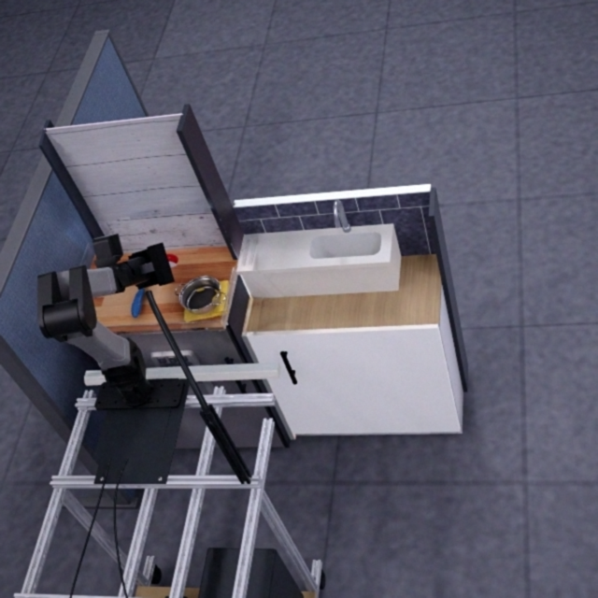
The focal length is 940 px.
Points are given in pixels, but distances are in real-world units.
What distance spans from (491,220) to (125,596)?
68.27 inches

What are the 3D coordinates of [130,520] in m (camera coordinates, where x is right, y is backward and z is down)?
(-0.462, -2.587, 0.608)

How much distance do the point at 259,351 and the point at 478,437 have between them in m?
0.645

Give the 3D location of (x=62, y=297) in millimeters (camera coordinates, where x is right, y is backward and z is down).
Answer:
(-450, -1794, -3)

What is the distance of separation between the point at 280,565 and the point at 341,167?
161.5cm

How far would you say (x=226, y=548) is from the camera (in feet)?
6.792

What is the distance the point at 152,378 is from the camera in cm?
209.0

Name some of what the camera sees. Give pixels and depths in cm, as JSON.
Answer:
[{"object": "white cabinet door", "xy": [331, 387], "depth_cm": 239.3}, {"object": "silver metal pot", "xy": [189, 293], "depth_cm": 221.5}]

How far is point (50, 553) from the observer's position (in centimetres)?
258.2

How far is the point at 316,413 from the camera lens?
8.206 ft

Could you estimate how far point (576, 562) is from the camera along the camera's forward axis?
222.1cm

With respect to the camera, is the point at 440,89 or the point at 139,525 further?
the point at 440,89

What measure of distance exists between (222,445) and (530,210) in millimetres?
1566

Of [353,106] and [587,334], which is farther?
[353,106]

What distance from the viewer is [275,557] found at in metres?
2.032

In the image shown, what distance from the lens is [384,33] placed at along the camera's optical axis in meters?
3.722

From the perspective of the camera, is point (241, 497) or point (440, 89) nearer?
point (241, 497)

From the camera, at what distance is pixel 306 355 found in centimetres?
229.7
